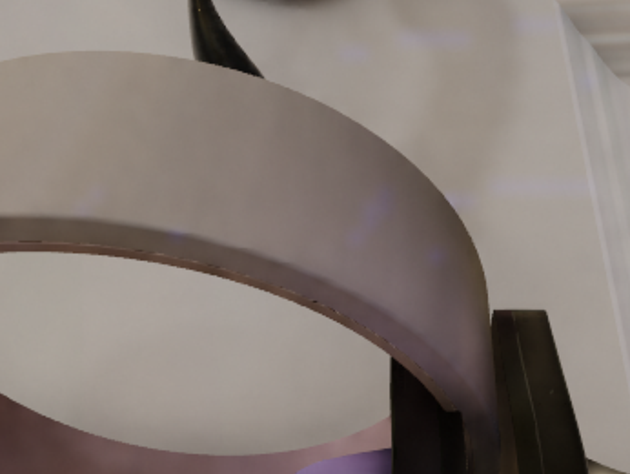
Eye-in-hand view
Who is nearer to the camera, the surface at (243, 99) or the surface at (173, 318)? surface at (243, 99)
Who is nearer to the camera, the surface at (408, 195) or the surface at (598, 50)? surface at (408, 195)
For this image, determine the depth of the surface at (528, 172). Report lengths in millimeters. 195
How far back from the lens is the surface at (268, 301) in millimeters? 185
